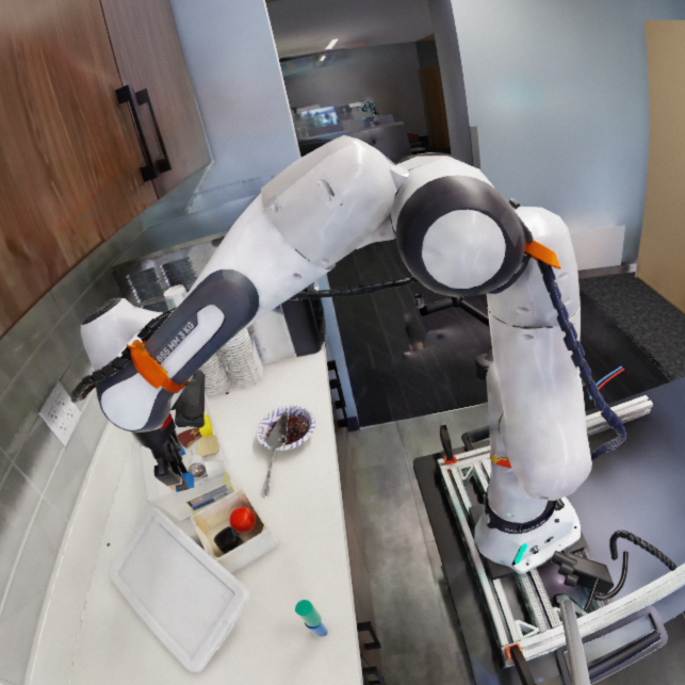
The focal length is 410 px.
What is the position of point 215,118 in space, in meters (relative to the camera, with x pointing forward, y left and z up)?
(1.253, 0.434, 0.786)

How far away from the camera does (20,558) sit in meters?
0.544

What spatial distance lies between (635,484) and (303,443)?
825 millimetres

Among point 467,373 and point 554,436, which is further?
point 467,373

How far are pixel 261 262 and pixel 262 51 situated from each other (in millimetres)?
1201

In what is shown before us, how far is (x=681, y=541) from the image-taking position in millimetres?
613

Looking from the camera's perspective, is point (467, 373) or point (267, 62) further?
point (467, 373)

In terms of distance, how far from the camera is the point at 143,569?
2.283 feet

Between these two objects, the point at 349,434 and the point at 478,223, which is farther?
the point at 349,434

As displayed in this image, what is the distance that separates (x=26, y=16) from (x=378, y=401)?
221.8cm

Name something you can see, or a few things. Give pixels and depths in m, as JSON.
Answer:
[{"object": "white tote lid", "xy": [178, 572], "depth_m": 0.669}, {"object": "serving utensil", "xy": [274, 439], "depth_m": 0.944}]

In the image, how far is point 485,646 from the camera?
0.579m

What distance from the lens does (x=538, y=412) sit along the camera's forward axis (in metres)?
0.443

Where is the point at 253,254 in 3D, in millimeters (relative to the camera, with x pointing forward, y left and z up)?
(373, 83, 83)

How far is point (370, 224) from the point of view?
1.222 feet

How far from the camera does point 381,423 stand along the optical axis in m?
2.148

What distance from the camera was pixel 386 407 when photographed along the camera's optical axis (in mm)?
2243

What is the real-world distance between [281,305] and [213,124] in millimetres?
722
